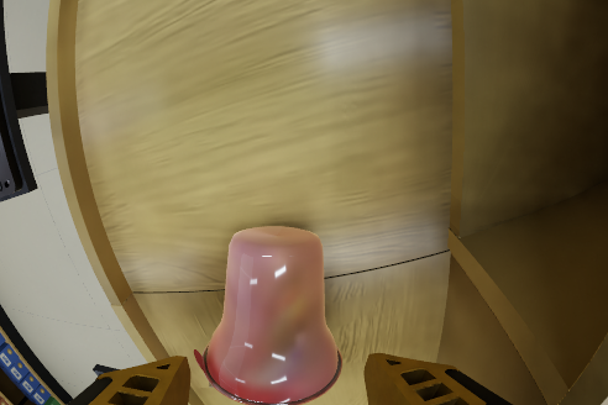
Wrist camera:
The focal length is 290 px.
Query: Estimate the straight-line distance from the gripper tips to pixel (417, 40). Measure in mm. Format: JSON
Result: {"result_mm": 179}
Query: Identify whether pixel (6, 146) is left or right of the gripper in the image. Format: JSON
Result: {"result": "left"}
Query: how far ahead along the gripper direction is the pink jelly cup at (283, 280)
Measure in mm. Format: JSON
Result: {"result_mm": 35}
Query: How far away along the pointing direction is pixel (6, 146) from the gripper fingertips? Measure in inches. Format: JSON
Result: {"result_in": 4}
